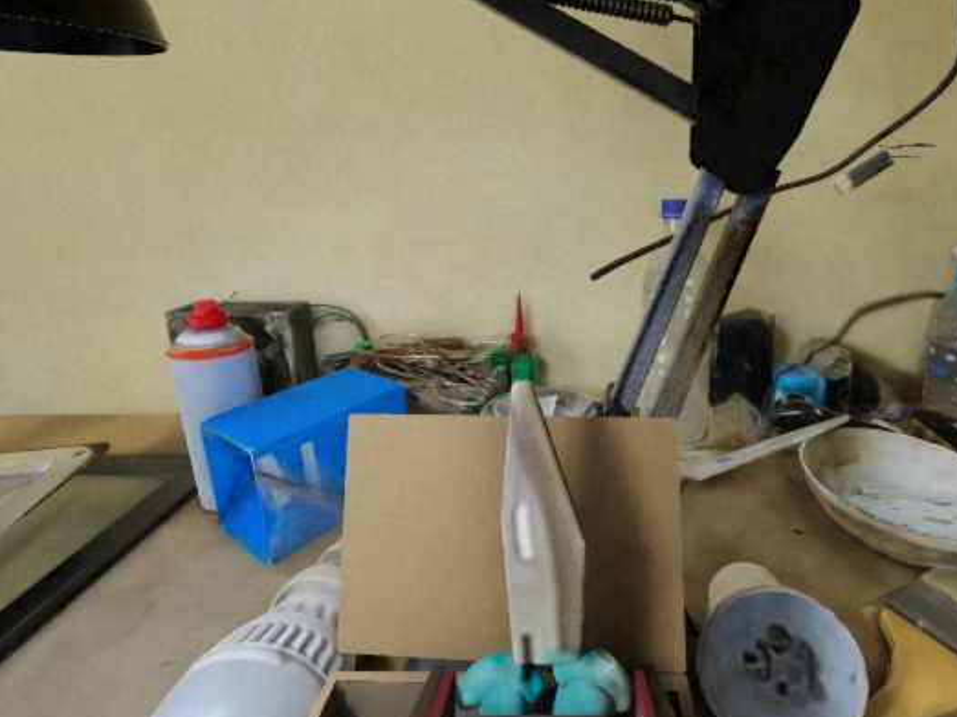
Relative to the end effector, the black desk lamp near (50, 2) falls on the left.
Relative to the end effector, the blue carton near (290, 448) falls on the left.
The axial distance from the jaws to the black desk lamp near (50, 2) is 0.014m.
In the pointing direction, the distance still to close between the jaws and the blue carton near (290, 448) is 0.190m.
